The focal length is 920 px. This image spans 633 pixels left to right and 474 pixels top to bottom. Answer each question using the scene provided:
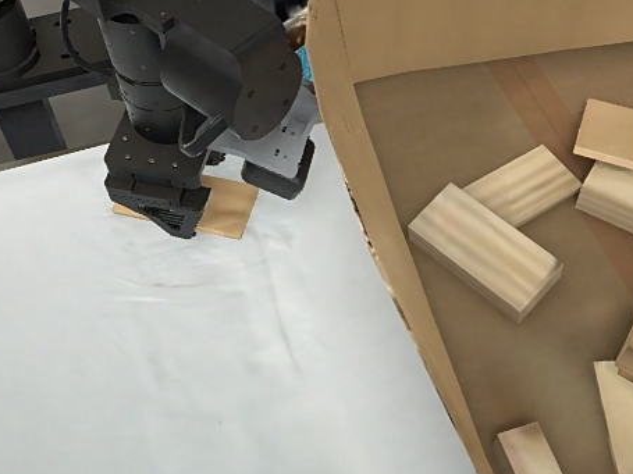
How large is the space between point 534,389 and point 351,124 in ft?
0.70

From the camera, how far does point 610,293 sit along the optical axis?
24.50 inches

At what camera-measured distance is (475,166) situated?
686mm

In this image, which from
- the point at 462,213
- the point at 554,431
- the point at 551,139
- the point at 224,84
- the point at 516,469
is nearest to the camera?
the point at 224,84

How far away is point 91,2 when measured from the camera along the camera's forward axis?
494mm

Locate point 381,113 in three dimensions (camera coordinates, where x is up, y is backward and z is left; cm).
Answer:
(9.7, -71.7, -5.1)

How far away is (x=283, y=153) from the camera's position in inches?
23.58

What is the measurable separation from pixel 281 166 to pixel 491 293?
16.2 centimetres

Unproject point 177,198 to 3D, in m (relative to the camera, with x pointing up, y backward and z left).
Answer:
(0.025, -0.604, 0.091)

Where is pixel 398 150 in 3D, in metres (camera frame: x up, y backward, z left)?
(0.065, -0.696, -0.062)

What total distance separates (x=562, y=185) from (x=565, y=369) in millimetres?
144

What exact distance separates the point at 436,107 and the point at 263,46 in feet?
0.87

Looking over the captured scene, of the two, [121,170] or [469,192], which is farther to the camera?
[469,192]

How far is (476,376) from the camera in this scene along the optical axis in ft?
1.94

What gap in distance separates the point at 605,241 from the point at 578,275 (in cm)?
3.7

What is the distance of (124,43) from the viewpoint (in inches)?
20.96

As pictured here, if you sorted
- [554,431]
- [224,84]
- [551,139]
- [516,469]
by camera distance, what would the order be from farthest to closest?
[551,139] → [554,431] → [516,469] → [224,84]

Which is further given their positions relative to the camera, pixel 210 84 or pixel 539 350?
pixel 539 350

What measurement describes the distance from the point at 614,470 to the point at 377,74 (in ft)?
1.15

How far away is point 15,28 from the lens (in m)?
0.73

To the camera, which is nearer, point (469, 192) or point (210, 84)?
point (210, 84)

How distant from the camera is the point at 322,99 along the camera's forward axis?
0.56m

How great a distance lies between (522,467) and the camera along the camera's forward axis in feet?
1.75
